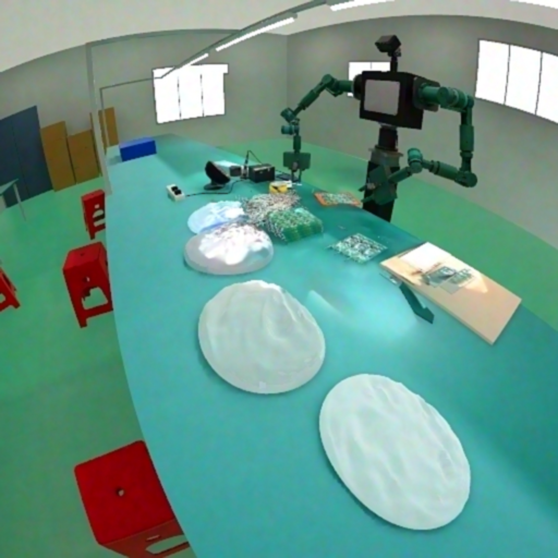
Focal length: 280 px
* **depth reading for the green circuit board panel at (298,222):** 109 centimetres
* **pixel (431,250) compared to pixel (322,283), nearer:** Pixel (322,283)
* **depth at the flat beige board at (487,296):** 80 centimetres
